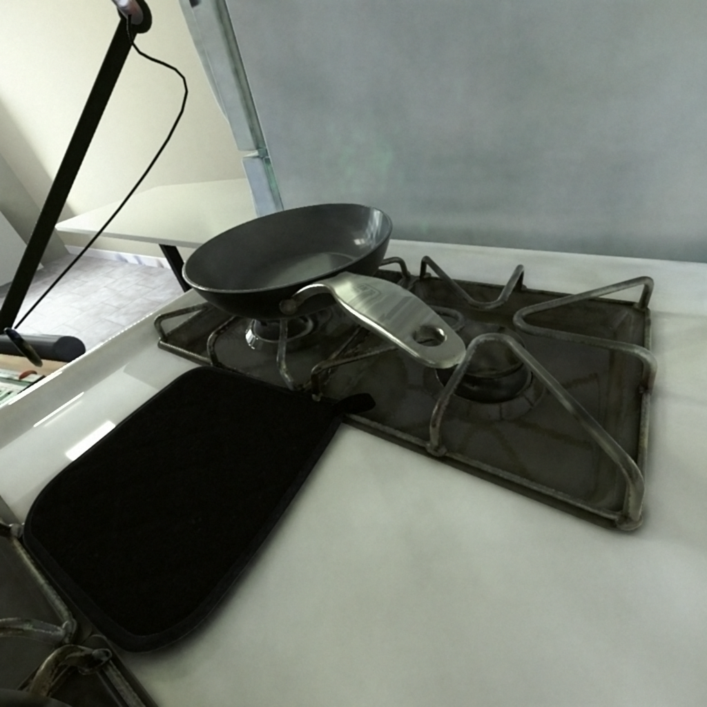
### need distance the black oven mat at (123,548) to the grate at (617,453)
10.8 inches

### Along the viewing direction, how far away is the grate at (617,453)?
6.7 inches

### Taking depth into account, what's the distance between the pale grey panel at (247,134) and the grey frying pan at (295,253)?
10.5 inches

### Range to the pale grey panel at (247,134)?
21.6 inches

### Depth of the grey frying pan at (295,253) from the viewer?
17.0 inches

### which one closer to camera, the black oven mat at (123,548) or pixel (696,664)?
pixel (696,664)

### the depth at pixel (146,457)?
10.3 inches

### Which is the more distant of pixel (589,483) and pixel (566,179)?
pixel (566,179)

